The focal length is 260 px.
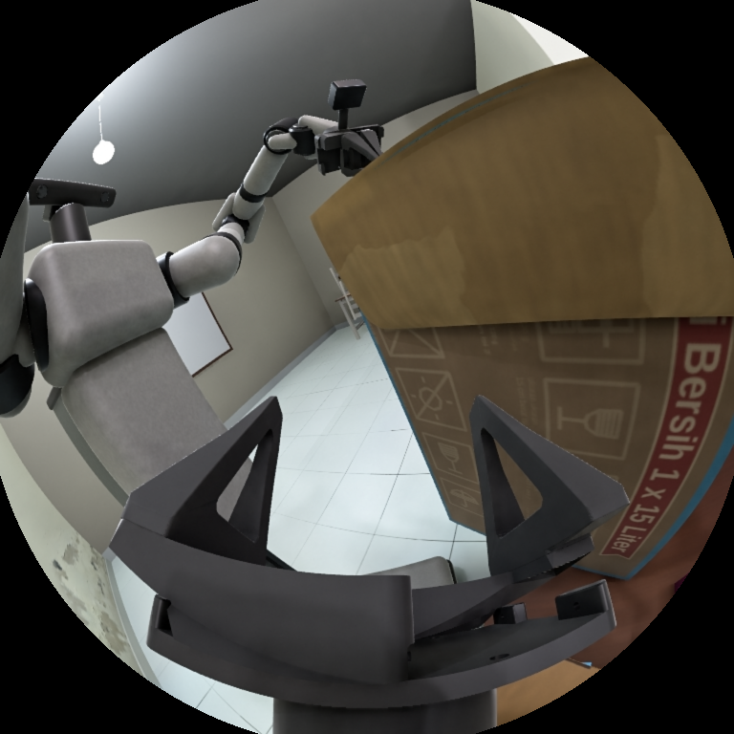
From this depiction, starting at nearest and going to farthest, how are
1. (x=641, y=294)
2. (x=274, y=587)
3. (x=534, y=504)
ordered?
(x=274, y=587), (x=641, y=294), (x=534, y=504)

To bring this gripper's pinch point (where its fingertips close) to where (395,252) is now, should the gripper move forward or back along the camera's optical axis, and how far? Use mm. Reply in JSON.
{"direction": "forward", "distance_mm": 35}

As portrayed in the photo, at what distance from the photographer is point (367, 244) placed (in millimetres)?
162

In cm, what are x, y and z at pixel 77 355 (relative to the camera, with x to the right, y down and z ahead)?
(-25.8, -1.1, 13.2)

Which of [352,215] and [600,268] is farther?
[352,215]

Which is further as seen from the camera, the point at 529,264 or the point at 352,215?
the point at 352,215

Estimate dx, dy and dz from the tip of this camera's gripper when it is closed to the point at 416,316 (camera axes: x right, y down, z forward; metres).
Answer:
(0.028, -0.051, 0.057)

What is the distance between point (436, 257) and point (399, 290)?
0.04 m

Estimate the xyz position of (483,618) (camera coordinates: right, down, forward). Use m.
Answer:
(0.045, 0.098, 0.062)

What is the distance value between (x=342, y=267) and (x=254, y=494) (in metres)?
0.17

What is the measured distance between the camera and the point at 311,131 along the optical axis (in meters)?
0.29

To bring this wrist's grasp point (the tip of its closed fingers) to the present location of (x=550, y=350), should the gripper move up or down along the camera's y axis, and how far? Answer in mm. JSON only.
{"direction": "up", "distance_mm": 27}

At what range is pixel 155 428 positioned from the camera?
215 mm

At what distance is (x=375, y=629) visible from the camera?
0.03m

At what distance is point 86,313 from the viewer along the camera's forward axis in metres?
0.14

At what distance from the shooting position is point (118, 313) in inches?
7.05

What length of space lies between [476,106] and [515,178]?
3.7 cm

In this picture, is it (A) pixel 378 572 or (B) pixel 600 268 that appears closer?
(B) pixel 600 268

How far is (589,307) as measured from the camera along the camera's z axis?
8.4 cm

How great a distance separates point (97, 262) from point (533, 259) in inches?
14.28

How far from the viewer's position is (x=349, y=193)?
146mm

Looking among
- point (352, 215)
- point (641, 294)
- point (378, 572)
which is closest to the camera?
point (641, 294)

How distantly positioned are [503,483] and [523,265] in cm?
9.6

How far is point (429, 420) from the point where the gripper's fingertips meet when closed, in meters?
0.14

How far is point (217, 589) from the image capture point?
0.03m

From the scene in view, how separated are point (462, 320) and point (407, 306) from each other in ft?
0.13

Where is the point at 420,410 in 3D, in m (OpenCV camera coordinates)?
(0.050, 0.041, 0.242)
